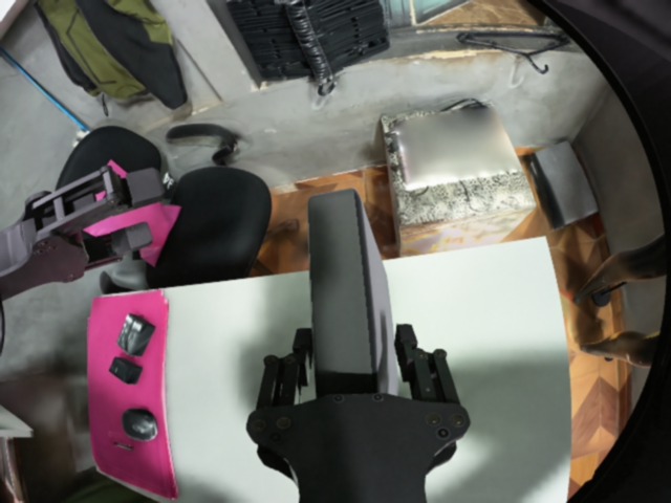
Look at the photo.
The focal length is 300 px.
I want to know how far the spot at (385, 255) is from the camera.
Roughly 48.0in
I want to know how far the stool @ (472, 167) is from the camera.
Roughly 30.6in
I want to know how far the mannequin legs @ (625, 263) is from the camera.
Roughly 23.8in
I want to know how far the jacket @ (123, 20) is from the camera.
Roughly 17.3in
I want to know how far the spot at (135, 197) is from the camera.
Roughly 5.0in
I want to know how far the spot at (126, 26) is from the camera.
Roughly 17.9in
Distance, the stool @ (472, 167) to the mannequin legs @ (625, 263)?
Roughly 22.5in
